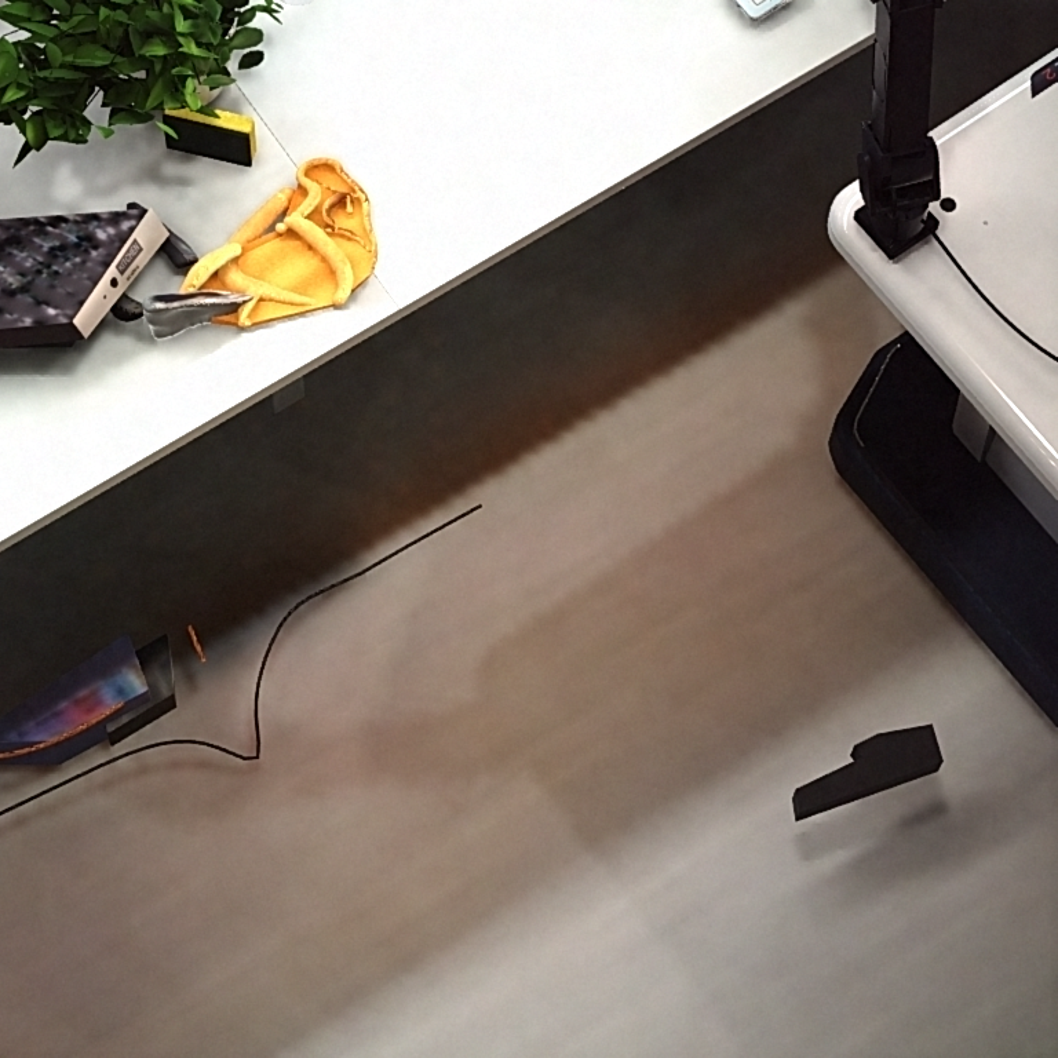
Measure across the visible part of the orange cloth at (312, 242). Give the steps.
Physical span ≈ 22.2 cm
Edges: (226, 325), (366, 193)
Span in pixels = √((366 - 226)² + (325 - 193)²) = 192 px
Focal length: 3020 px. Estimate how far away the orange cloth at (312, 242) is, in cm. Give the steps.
Distance = focal length × physical span / span in pixels = 3020 × 22.2 / 192 = 349.2 cm
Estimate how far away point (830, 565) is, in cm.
399.7
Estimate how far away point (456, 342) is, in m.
4.133
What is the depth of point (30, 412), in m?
3.278
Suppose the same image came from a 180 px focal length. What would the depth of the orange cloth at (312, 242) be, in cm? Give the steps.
Distance = focal length × physical span / span in pixels = 180 × 22.2 / 192 = 20.8 cm
